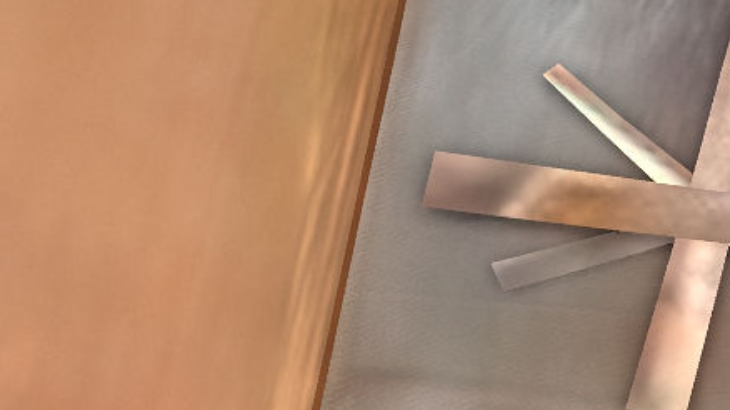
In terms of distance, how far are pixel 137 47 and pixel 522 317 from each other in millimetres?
299

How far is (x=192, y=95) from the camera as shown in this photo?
64.73 inches

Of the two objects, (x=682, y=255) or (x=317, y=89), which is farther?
(x=317, y=89)

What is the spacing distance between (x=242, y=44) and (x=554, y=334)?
0.276m

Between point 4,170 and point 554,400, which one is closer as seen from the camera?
point 554,400

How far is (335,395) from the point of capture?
150.2 cm

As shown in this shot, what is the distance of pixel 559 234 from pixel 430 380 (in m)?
0.117

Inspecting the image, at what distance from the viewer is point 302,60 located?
5.426 ft

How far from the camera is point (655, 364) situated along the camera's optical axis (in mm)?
1493

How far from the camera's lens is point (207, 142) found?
1621mm

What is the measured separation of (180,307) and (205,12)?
8.42 inches

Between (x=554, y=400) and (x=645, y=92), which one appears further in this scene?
(x=645, y=92)

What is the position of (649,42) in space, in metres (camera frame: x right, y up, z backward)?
(0.161, 0.092, -1.648)

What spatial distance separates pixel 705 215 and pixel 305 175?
0.722ft

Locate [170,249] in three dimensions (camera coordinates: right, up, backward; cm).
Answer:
(-10.5, -2.4, -157.5)

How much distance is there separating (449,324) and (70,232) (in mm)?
220

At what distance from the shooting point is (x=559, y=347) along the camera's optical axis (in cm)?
151.0

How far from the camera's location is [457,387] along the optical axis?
4.914 ft

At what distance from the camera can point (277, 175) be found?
5.250 feet

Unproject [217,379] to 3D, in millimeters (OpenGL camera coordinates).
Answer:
(-77, -91, -1517)

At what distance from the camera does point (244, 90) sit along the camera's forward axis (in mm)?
1643
